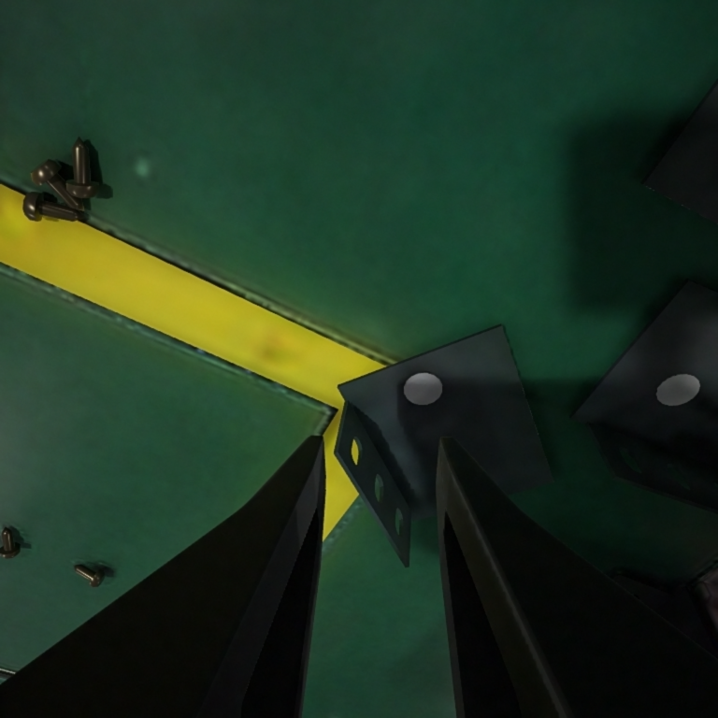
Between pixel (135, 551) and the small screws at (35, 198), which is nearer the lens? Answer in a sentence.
That's the small screws at (35, 198).
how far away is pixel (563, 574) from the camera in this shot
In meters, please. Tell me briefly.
Somewhere near 0.062 m.
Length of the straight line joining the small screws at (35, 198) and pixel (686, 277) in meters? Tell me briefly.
Close to 0.157 m.
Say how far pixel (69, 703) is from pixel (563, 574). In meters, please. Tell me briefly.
0.050 m
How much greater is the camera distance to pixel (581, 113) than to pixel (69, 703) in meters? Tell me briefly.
Something like 0.072 m.
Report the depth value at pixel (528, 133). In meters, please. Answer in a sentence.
I'd estimate 0.118 m.
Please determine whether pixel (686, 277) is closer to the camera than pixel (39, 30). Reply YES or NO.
NO.
